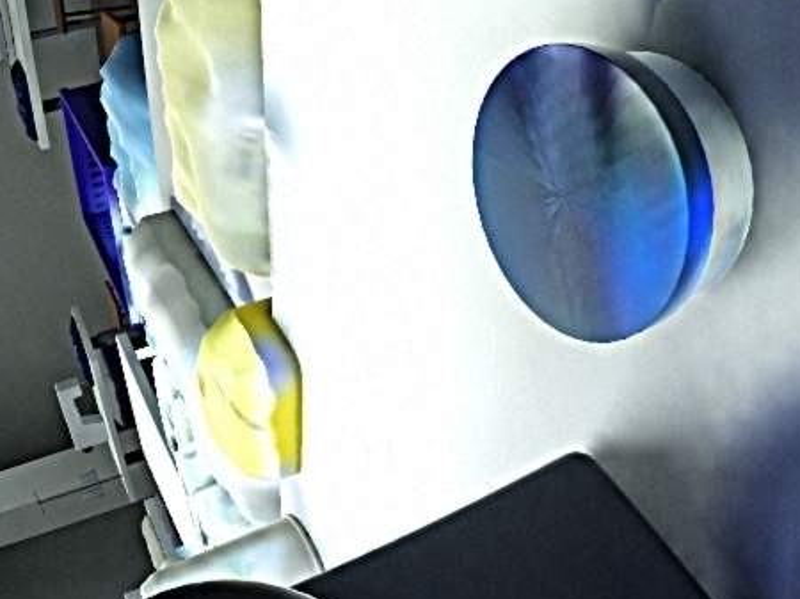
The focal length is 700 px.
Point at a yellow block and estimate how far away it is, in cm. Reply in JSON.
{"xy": [249, 400], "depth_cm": 48.6}
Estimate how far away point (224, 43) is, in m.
0.386
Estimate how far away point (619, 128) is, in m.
0.136
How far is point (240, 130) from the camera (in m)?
0.418
